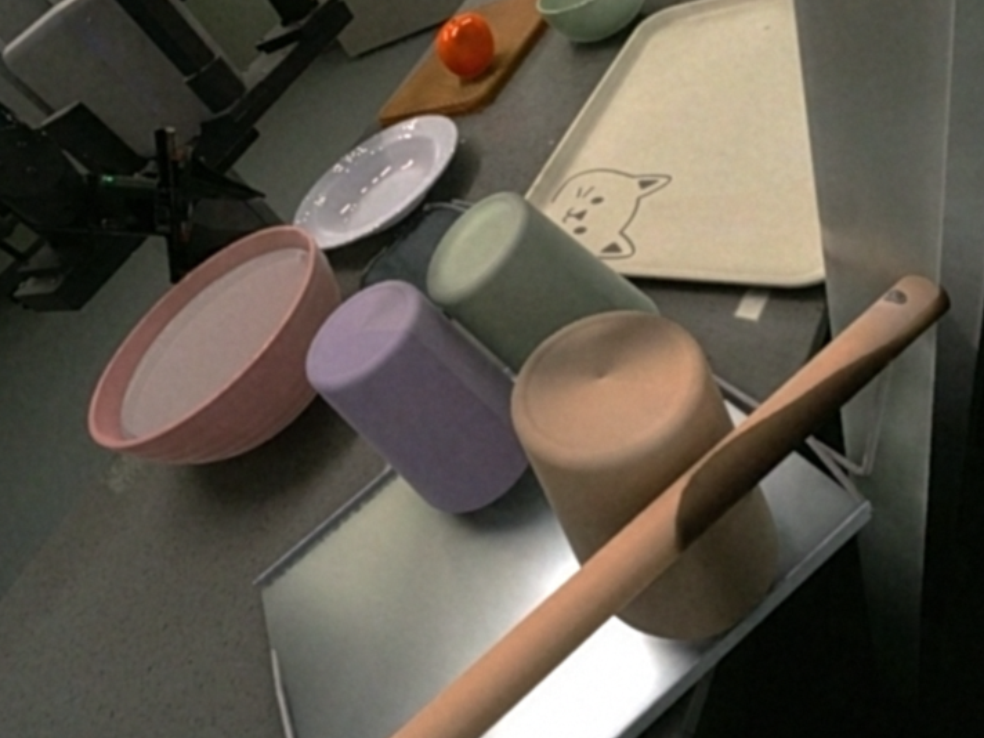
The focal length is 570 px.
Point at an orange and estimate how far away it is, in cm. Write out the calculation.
Position in the image: (459, 51)
Opposite edges: (440, 58), (491, 33)
Size in the image = √((491 − 440)² + (58 − 33)²) = 57 px
True size ≈ 7.2 cm
Depth = focal length × true size ÷ size in the image = 570 × 7.2 ÷ 57 = 72.0 cm
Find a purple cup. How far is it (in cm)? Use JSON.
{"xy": [408, 400], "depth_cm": 25.8}
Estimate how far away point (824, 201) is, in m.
0.17
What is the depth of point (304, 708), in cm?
30.5
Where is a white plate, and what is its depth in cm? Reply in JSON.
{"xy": [373, 178], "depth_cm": 72.7}
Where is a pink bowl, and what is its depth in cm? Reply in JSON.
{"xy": [275, 384], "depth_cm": 42.4}
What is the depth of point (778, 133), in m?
0.44
